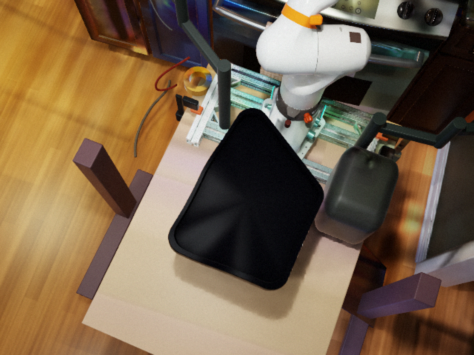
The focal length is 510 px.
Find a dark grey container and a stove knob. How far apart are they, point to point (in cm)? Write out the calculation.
Dark grey container: pixel (370, 194), depth: about 118.6 cm
Stove knob: pixel (406, 7), depth: about 144.8 cm
Offset in the image plane: about 55.5 cm
Depth offset = 144.8 - 118.6 = 26.2 cm
Distance = sqrt(offset in the image plane^2 + depth offset^2) = sqrt(55.5^2 + 26.2^2) = 61.4 cm
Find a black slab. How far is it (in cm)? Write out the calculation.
Location: (261, 202)
Edges: (219, 271), (288, 144)
Size in the image = sqrt((288 - 219)^2 + (271 - 144)^2) = 145 px
Real size: about 34.3 cm
Depth = focal length * real size / size in the image = 510 * 34.3 / 145 = 120.6 cm
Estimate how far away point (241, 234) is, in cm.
113.8
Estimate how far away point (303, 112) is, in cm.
131.1
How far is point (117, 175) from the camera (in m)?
1.711
